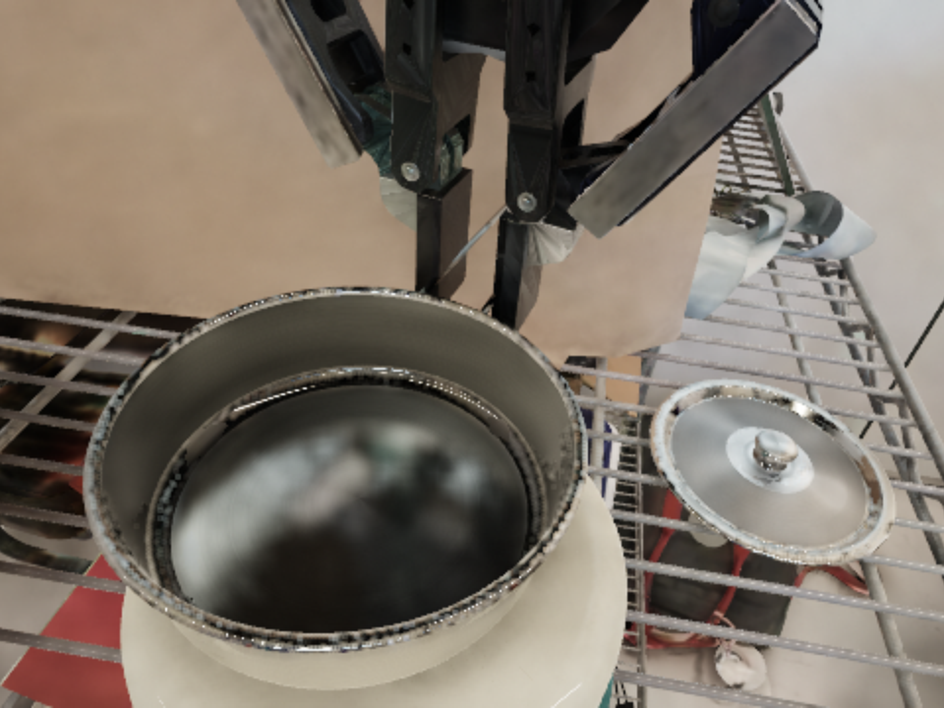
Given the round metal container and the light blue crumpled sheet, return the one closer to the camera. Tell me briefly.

The round metal container is nearer the lens.

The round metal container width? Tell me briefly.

Around 9.4 cm, I'd say.

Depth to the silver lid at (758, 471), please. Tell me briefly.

Approximately 26.5 cm.

